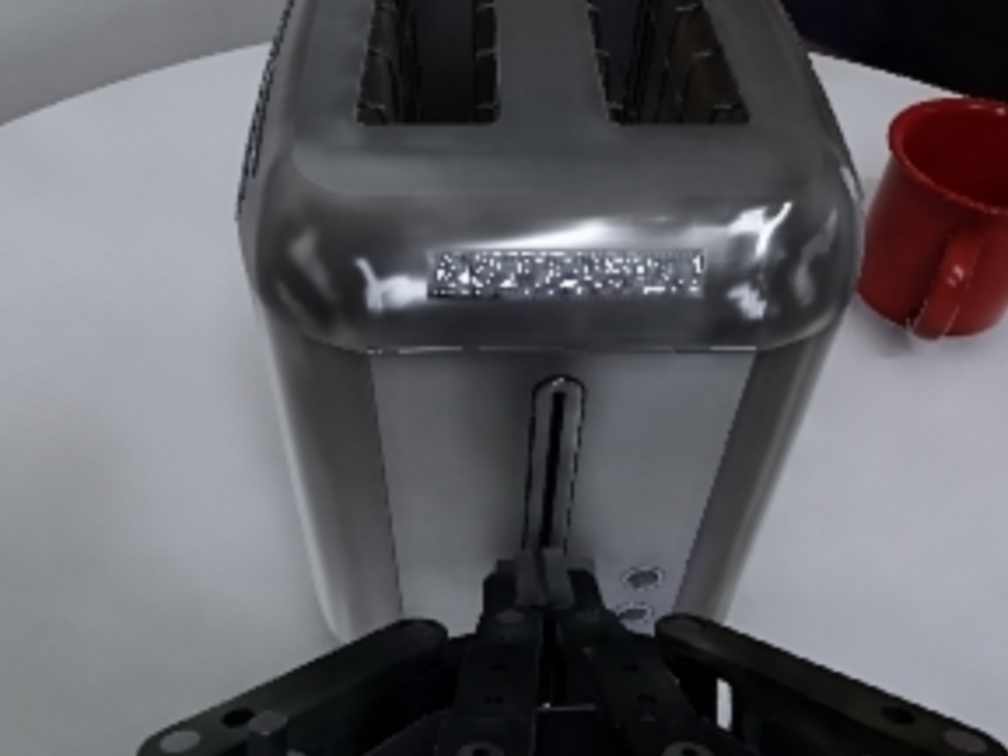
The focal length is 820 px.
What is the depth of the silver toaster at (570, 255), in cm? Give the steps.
Real size ~ 12.9 cm
Edges: (245, 263), (864, 249)
Apparent size = sqrt((864 - 245)**2 + (263 - 249)**2) = 619 px
Depth = focal length * real size / apparent size = 820 * 12.9 / 619 = 17.1 cm
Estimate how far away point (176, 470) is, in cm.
35.1
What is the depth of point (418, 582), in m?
0.232
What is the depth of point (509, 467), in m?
0.196
